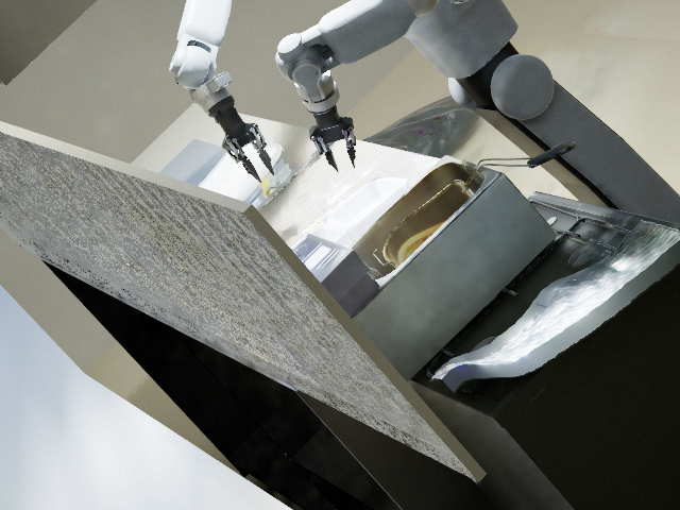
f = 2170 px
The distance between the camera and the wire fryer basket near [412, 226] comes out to 4.24 m.
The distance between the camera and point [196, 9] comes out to 4.92 m.
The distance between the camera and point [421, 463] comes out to 4.45 m.
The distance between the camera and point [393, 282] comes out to 4.01 m.
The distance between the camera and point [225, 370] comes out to 5.14 m.
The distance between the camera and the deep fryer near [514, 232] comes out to 4.08 m.
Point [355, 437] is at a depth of 4.39 m.
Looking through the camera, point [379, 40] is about 4.24 m away.
